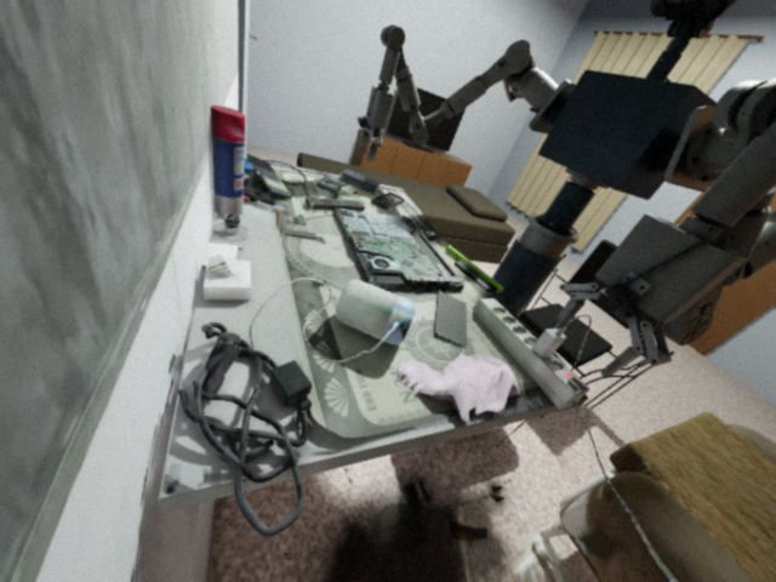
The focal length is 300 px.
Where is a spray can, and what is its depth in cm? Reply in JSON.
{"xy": [230, 138], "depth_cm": 55.8}
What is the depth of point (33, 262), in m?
0.120
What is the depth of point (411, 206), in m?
1.078
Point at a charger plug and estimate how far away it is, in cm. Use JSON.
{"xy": [552, 341], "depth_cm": 50.4}
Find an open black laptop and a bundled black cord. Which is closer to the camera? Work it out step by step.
Open black laptop: pixel (398, 254), depth ≈ 70.8 cm
Bundled black cord: pixel (291, 375), depth ≈ 36.2 cm
Comparison: 36.2 < 70.8
Answer: bundled black cord
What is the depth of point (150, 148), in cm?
24.2
